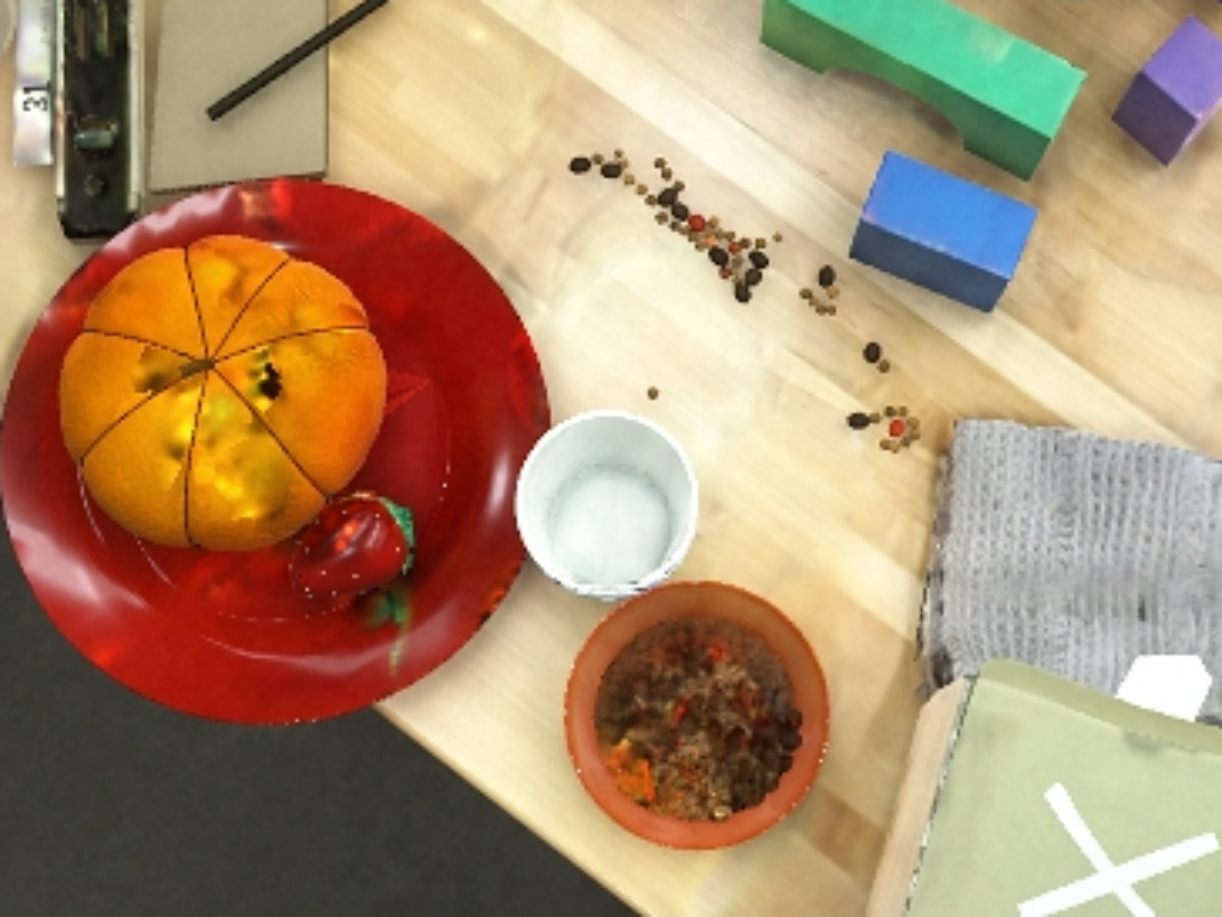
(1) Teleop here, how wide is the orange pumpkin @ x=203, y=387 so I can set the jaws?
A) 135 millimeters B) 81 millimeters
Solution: A
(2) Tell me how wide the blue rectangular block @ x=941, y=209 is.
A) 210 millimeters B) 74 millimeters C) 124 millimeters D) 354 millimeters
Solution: B
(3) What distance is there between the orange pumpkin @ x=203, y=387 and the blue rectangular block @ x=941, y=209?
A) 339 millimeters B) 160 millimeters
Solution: A
